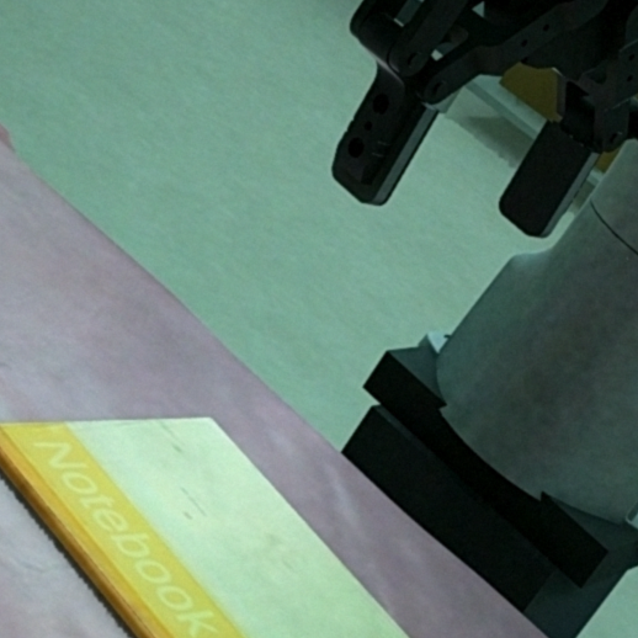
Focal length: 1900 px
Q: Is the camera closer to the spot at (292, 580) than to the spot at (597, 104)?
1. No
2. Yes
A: 1. No
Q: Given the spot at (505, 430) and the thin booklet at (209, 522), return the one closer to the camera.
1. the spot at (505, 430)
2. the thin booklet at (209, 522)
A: 2. the thin booklet at (209, 522)
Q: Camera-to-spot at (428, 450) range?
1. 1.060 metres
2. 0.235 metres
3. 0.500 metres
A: 1. 1.060 metres
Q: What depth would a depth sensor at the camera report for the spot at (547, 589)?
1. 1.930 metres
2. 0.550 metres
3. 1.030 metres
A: 3. 1.030 metres
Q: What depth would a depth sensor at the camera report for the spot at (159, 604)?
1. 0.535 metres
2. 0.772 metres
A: 2. 0.772 metres
